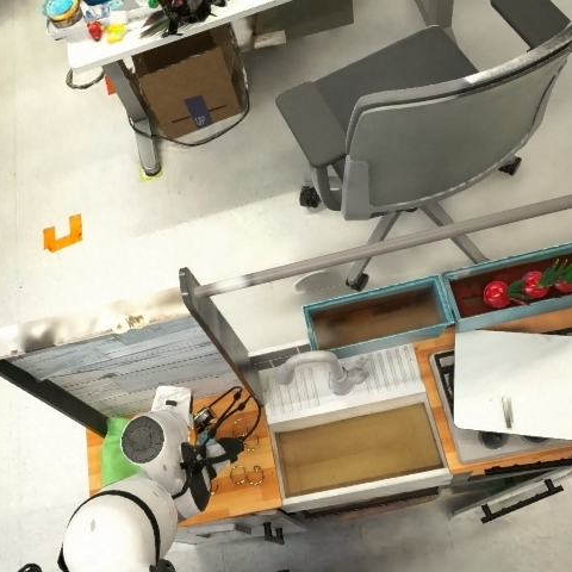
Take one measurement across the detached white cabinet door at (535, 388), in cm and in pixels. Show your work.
Actual size ~ 19.9 cm
Opposite edges: (532, 436), (539, 333)
Size in the image = sqrt((539 - 532)**2 + (436 - 333)**2) = 103 px
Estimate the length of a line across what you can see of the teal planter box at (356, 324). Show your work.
Actual size ~ 26.1 cm
Opposite edges: (308, 336), (447, 303)
Size in the image = sqrt((447 - 308)**2 + (336 - 303)**2) = 143 px
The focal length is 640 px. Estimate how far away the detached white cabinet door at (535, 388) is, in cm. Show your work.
Distance from the camera = focal length * actual size / size in the image = 640 * 19.9 / 103 = 123.7 cm
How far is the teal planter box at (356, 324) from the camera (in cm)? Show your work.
Distance from the camera = focal length * actual size / size in the image = 640 * 26.1 / 143 = 116.8 cm
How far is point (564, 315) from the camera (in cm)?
127.2
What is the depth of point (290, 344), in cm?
127.0
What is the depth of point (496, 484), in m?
1.70
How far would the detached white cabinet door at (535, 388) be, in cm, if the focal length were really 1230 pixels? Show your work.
Distance from the camera = focal length * actual size / size in the image = 1230 * 19.9 / 103 = 237.6 cm
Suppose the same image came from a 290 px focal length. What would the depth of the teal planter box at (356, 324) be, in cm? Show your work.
Distance from the camera = focal length * actual size / size in the image = 290 * 26.1 / 143 = 52.9 cm
